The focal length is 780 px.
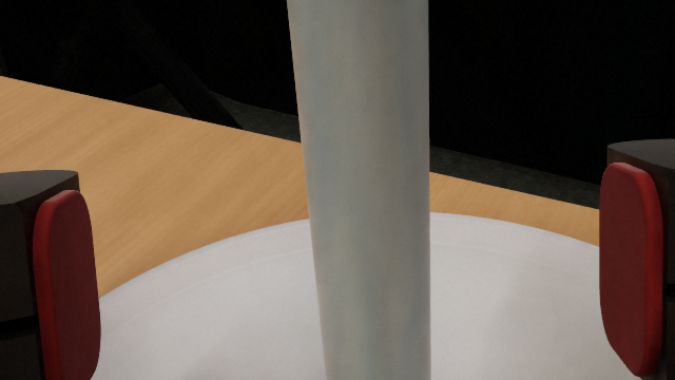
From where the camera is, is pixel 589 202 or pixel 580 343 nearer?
pixel 580 343

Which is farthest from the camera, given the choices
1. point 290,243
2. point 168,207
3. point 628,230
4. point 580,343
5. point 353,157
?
point 168,207

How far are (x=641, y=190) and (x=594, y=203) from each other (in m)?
1.248

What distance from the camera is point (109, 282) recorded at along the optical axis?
0.247 metres

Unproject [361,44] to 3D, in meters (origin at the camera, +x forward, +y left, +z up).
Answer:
(0.100, -0.003, 0.019)

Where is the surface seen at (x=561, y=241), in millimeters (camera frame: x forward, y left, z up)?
(229, -66, -15)

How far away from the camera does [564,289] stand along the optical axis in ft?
0.706

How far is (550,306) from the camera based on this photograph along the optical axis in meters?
0.209

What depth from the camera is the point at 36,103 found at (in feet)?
1.173

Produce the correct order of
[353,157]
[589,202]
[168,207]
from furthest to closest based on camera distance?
[589,202]
[168,207]
[353,157]

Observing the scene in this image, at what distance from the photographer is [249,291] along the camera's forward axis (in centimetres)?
22.2

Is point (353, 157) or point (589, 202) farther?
point (589, 202)

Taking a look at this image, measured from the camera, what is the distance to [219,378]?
0.637 feet

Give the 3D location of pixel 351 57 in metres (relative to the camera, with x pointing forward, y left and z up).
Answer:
(0.101, -0.002, 0.017)

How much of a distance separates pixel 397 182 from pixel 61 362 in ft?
0.197

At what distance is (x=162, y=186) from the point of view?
292mm

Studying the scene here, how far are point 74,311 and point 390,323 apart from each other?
0.054 m

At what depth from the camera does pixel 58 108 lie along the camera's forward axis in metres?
0.353

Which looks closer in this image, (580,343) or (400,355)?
(400,355)

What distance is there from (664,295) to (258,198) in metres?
0.178

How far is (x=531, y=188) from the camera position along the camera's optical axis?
1358 mm

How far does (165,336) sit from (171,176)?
3.94 inches
